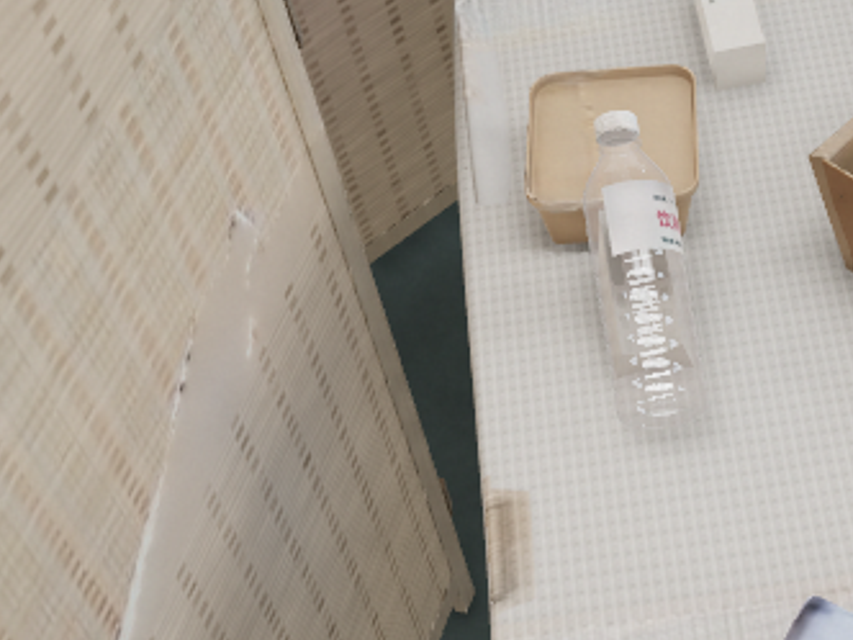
In real life, the clear plastic bottle located at (651, 384) is about 19 cm long.
The clear plastic bottle located at (651, 384) measures 6 cm across.
